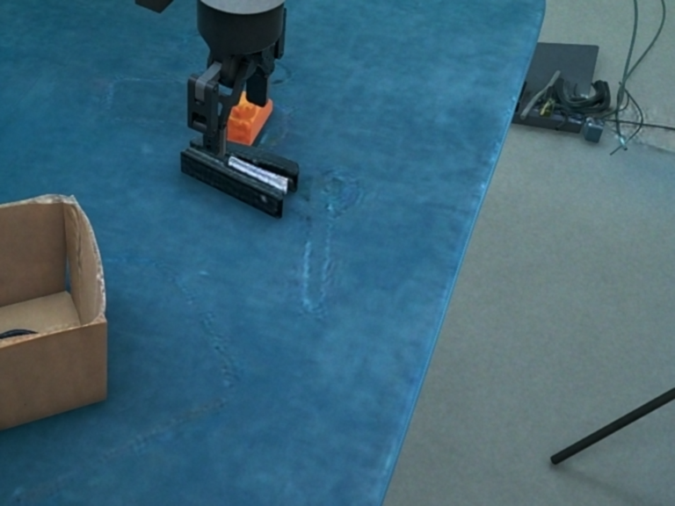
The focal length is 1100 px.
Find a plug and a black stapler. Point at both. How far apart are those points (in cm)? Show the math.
Plug: pixel (591, 130), depth ~ 226.8 cm
Black stapler: pixel (260, 171), depth ~ 108.5 cm
Difference in the image plane ~ 62.4 cm
Depth difference = 226.8 - 108.5 = 118.3 cm
Total distance = sqrt(difference in the image plane**2 + depth difference**2) = sqrt(62.4**2 + 118.3**2) = 133.7 cm
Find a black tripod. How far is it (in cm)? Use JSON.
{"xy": [667, 397], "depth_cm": 168.0}
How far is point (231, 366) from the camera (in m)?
0.956
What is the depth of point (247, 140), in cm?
113.3
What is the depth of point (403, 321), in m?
1.006
